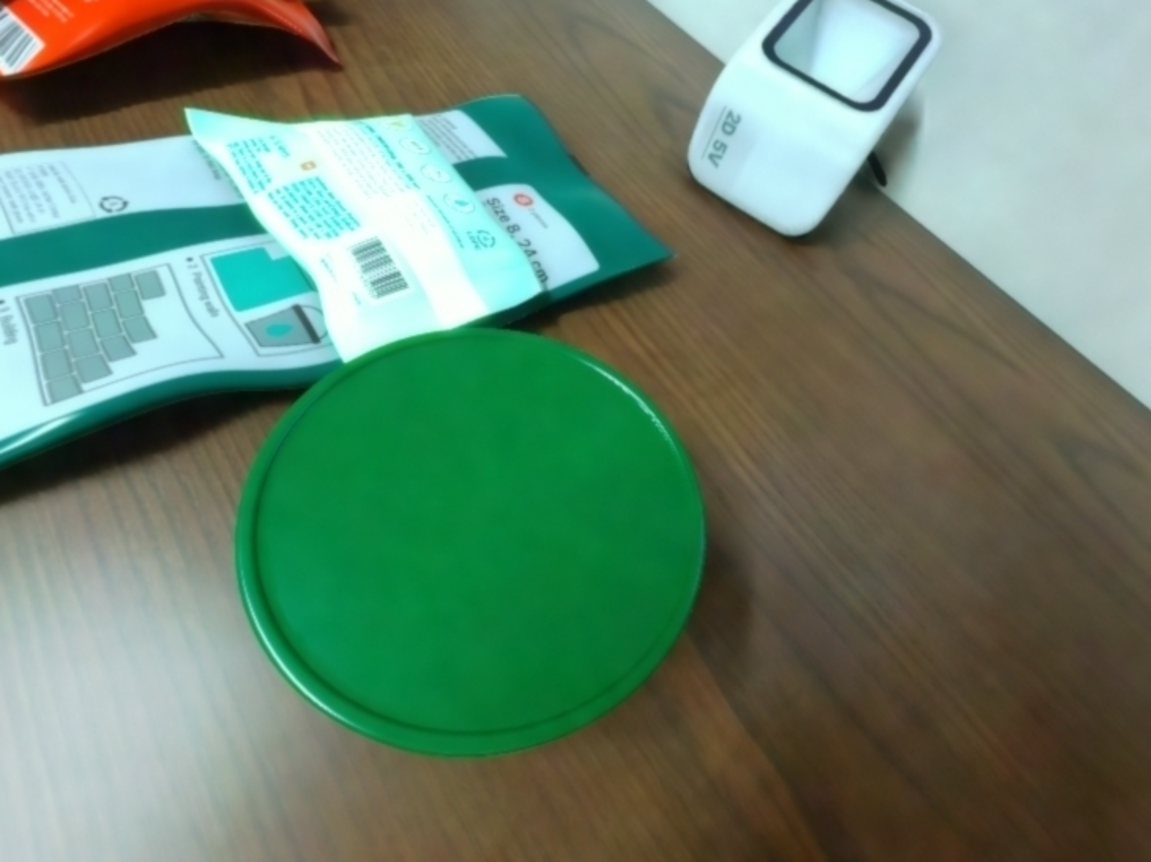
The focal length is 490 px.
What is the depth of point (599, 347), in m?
0.211
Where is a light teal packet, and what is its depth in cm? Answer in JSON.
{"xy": [391, 260], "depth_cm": 16.6}
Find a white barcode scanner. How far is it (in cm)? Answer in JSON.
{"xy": [822, 74], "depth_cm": 30.3}
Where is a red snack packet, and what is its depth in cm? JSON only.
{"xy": [93, 2], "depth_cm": 20.1}
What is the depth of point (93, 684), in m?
0.116
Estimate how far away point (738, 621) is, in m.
0.163
